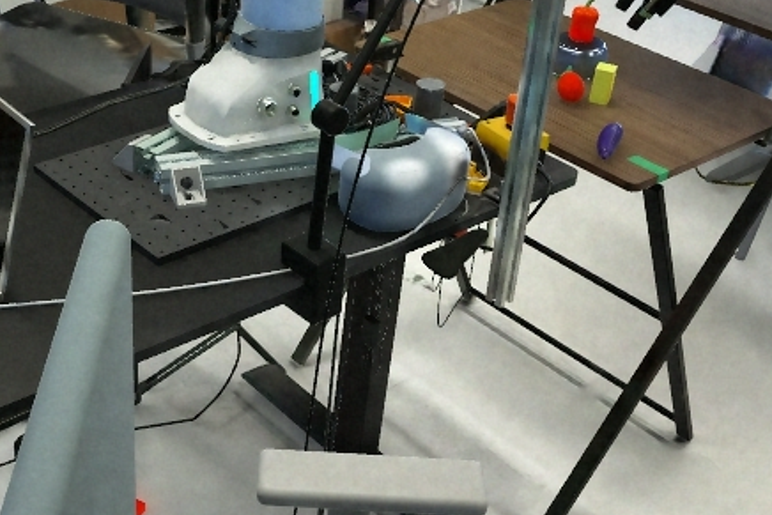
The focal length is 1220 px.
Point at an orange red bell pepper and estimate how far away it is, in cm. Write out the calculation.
Position in the image: (588, 16)
Edge pixels: (580, 42), (588, 0)
Size in pixels = √((588 − 580)² + (42 − 0)²) = 43 px
Real size ≈ 7.1 cm
Depth = focal length × real size ÷ size in pixels = 1220 × 7.1 ÷ 43 = 201.4 cm
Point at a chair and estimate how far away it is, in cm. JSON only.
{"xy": [78, 496], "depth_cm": 83.5}
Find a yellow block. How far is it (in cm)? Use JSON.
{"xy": [602, 69], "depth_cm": 198.5}
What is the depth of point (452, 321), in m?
2.725
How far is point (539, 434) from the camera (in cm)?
241.2
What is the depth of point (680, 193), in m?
3.278
